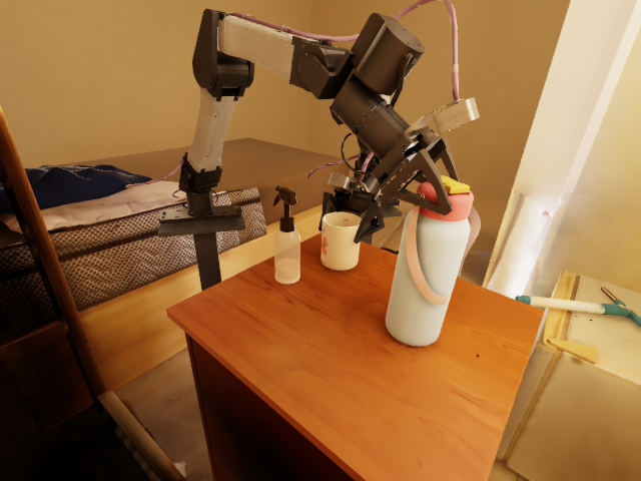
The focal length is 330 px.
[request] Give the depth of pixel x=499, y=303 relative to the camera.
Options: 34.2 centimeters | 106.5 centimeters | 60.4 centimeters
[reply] 60.4 centimeters
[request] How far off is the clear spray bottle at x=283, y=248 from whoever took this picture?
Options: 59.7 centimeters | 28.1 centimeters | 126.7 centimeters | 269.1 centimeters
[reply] 59.7 centimeters
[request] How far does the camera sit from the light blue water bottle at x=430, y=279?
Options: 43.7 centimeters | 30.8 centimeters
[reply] 43.7 centimeters
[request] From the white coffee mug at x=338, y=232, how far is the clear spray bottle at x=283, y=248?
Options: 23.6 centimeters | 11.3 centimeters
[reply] 11.3 centimeters
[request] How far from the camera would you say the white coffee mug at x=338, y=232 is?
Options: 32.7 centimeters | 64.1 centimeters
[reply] 64.1 centimeters
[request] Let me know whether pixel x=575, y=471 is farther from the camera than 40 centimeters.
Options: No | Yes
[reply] Yes
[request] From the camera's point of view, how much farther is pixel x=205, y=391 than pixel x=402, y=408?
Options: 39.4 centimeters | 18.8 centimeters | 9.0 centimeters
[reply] 18.8 centimeters
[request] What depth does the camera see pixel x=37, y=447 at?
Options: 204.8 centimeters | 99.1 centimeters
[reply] 99.1 centimeters
